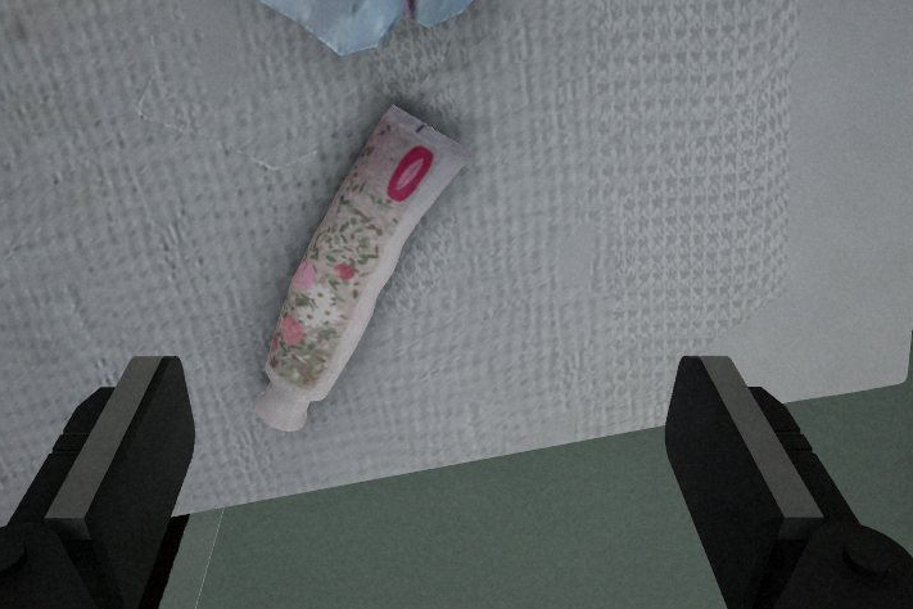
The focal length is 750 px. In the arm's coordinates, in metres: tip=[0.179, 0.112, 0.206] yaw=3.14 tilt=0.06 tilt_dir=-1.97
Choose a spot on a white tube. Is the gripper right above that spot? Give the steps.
White tube: at (369, 251)
Where the gripper would land: (411, 75)
Error right in the image ≈ -0.022 m
Error up in the image ≈ -0.083 m
Image right, in the arm's axes = (cos(yaw), sin(yaw)) = (cos(3.14), sin(3.14)) = (-1.000, 0.002)
Image up, in the arm's axes = (-sin(yaw), cos(yaw)) = (-0.002, -1.000)
Move = error right · image right + error up · image up = -0.022 · (-1.000, 0.002) + (-0.083) · (-0.002, -1.000) = (0.022, 0.083) m
Target = tip + move = (0.179, 0.112) + (0.022, 0.083) = (0.201, 0.195) m
Length of the move = √(0.022² + 0.083²) = 0.086 m
Lined up (within 0.02 m)? 0.086 ≥ 0.02, so no
